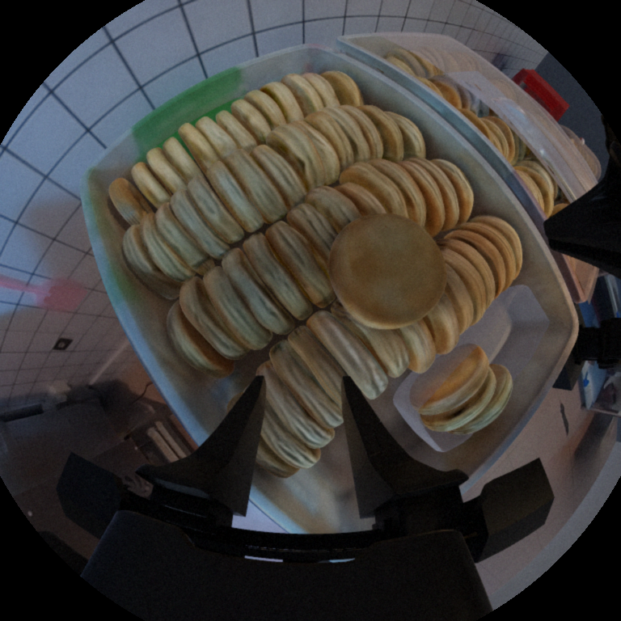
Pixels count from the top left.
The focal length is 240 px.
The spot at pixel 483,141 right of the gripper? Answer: yes
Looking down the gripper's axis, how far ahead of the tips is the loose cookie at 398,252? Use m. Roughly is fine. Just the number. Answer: 0.09
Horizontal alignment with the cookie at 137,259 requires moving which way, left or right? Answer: left
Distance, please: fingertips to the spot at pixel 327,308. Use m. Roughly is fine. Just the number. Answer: 0.16
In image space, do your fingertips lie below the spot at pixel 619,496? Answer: no
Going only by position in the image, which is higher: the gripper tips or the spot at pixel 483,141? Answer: the spot at pixel 483,141
